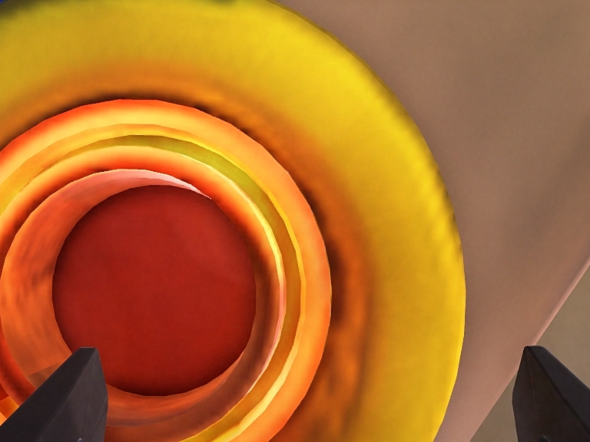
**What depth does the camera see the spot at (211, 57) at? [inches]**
Approx. 6.0 in.

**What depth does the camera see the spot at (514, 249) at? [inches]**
Approx. 8.0 in.

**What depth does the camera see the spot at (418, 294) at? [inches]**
Approx. 5.9 in.

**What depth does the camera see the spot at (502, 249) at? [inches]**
Approx. 8.0 in.

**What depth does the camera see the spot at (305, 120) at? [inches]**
Approx. 6.0 in.

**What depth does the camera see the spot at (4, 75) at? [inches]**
Approx. 6.0 in.

